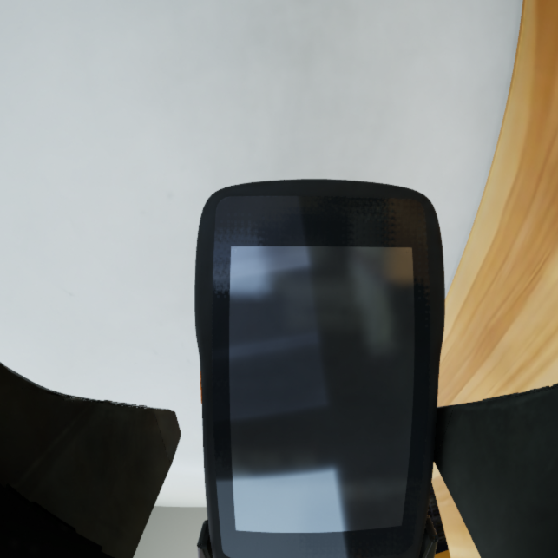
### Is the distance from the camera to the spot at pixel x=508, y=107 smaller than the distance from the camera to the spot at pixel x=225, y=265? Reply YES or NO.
NO

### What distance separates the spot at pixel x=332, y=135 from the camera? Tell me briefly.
256 millimeters or so.

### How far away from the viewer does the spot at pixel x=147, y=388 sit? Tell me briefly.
Maybe 564 millimeters.

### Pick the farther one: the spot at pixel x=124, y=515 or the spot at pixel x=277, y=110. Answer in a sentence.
The spot at pixel x=277, y=110 is further away.

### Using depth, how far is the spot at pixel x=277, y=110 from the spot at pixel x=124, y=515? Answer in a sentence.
It comes to 255 millimeters.

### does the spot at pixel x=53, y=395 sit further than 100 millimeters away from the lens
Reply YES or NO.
NO

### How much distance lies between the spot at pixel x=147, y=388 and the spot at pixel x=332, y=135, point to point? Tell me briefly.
Close to 519 millimeters.

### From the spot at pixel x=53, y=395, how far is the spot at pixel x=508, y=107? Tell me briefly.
About 349 millimeters apart.

